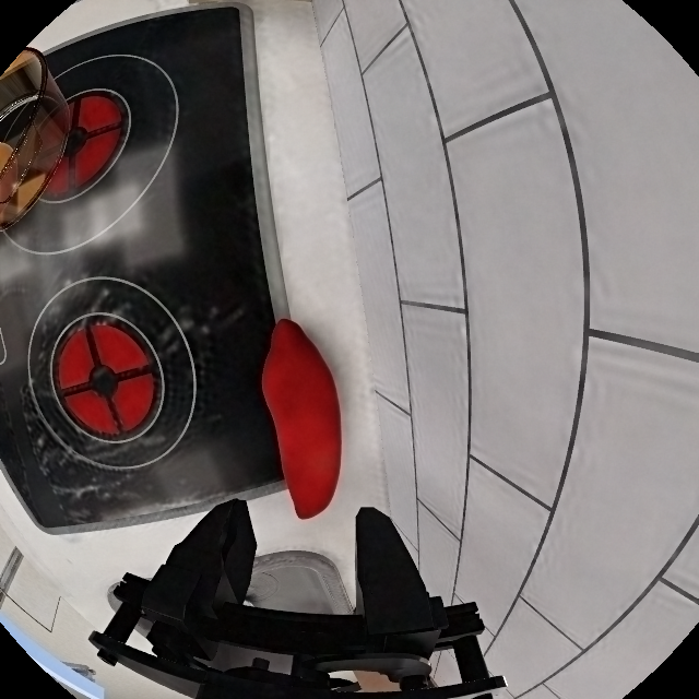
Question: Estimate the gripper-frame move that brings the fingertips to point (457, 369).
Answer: Right: 5.0cm / up: 5.7cm / forward: 0.8cm.

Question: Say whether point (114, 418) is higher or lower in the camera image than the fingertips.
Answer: Higher.

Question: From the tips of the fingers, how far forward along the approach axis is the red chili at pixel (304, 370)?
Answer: 2.9cm.

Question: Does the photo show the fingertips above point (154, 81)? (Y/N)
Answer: N.

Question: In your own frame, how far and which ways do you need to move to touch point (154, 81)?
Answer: Left: 7.5cm / up: 18.8cm / forward: 2.1cm.

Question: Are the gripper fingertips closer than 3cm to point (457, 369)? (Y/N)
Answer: N.

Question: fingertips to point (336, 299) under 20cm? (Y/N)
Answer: Y.

